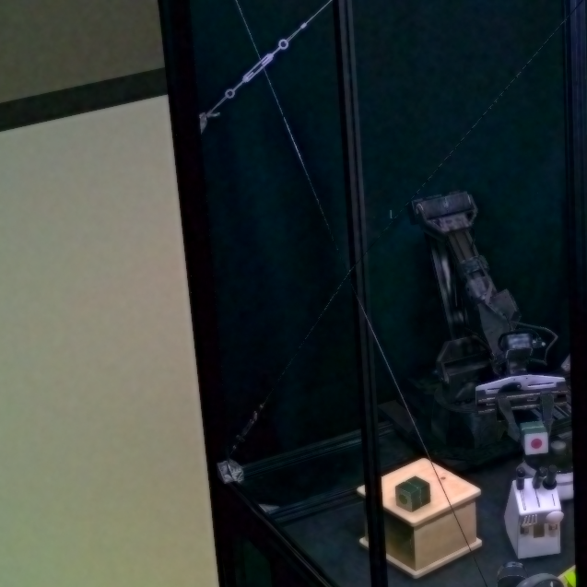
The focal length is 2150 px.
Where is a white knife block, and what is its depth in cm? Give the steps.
Position in the image: (541, 533)
Opposite edges: (528, 478), (538, 555)
Size in the image = √((538 - 528)² + (555 - 478)²) = 78 px
True size ≈ 13.5 cm
Depth = focal length × true size / size in the image = 2150 × 13.5 / 78 = 372.1 cm
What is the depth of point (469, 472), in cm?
382.8
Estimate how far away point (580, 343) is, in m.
2.557
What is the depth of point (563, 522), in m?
3.666
